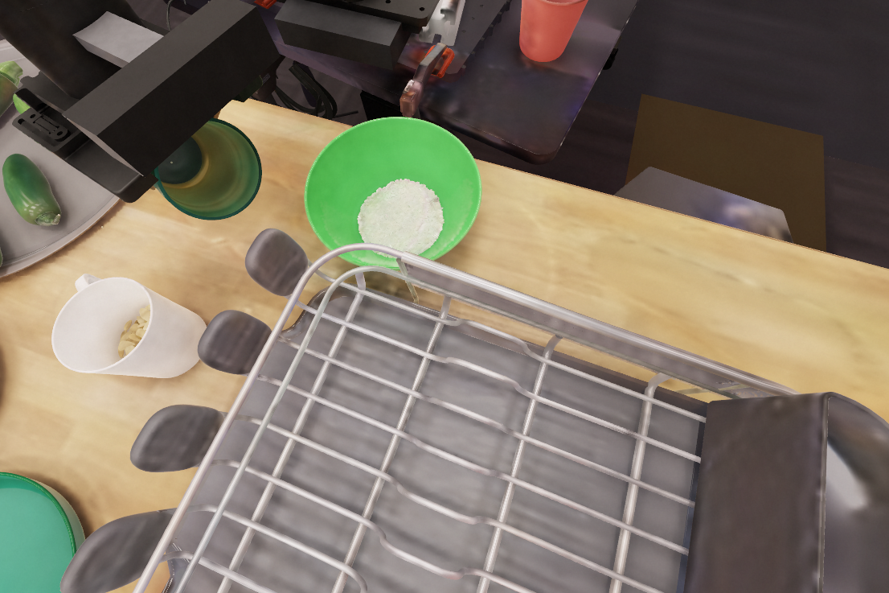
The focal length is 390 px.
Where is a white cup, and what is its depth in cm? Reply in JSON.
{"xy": [92, 339], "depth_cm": 32.0}
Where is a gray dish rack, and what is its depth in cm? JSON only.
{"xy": [360, 459], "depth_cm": 31.2}
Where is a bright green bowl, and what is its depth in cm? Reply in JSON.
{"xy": [409, 148], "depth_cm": 40.1}
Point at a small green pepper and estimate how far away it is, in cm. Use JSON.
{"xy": [34, 205], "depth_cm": 38.9}
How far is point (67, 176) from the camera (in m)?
0.437
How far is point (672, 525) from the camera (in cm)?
28.5
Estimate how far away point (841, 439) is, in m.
0.224
